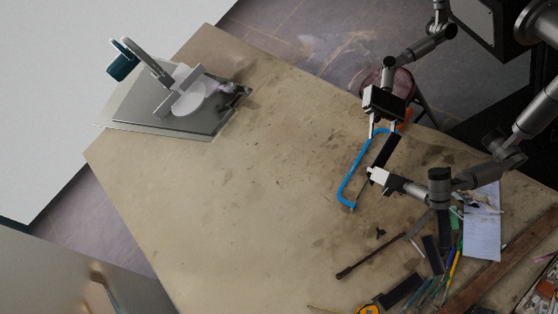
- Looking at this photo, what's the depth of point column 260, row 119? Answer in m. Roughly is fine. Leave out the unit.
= 2.0
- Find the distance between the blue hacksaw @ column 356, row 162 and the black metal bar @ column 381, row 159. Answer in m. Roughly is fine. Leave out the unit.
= 0.3
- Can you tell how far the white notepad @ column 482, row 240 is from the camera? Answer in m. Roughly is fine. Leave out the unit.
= 1.2
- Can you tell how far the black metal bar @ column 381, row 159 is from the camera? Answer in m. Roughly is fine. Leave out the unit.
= 1.3
